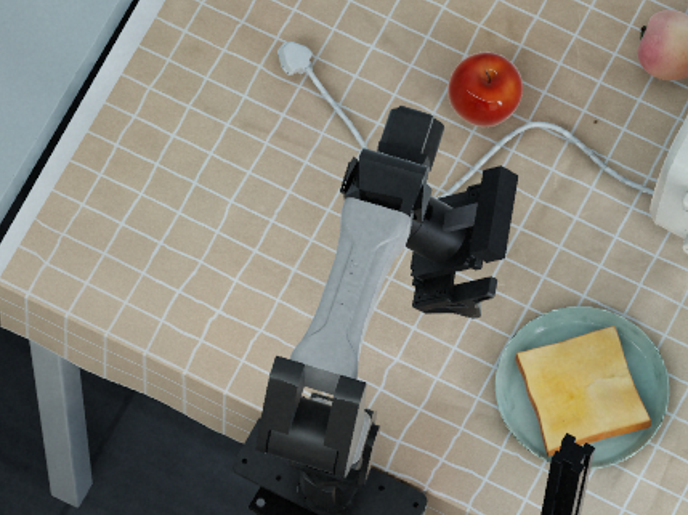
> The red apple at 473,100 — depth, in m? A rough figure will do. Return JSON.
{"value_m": 4.4}
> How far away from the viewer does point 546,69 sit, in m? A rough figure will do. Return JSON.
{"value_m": 4.5}
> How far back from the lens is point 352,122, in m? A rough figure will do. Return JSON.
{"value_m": 4.5}
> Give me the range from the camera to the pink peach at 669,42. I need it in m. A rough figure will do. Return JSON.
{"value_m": 4.4}
